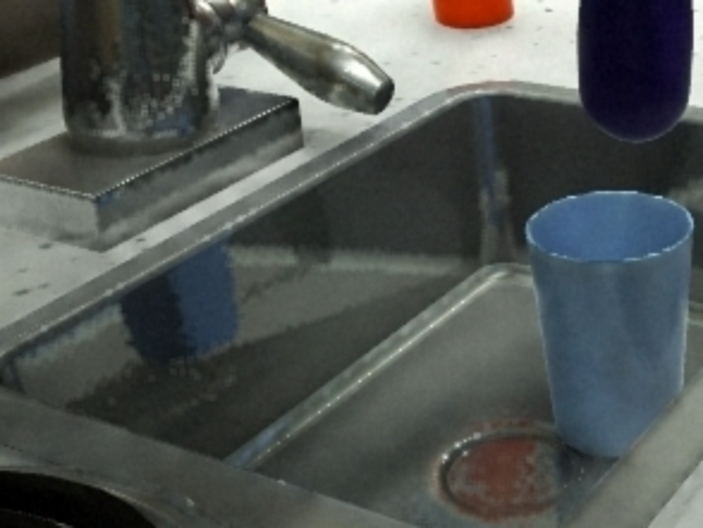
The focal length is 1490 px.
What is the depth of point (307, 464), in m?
0.439
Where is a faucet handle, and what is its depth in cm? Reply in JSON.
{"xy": [357, 72], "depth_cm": 47.3}
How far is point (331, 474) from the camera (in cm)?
43.4
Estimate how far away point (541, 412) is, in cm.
46.0
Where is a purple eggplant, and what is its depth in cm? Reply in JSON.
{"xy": [653, 84], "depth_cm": 37.1}
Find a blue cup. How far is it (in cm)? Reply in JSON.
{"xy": [613, 249], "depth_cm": 45.5}
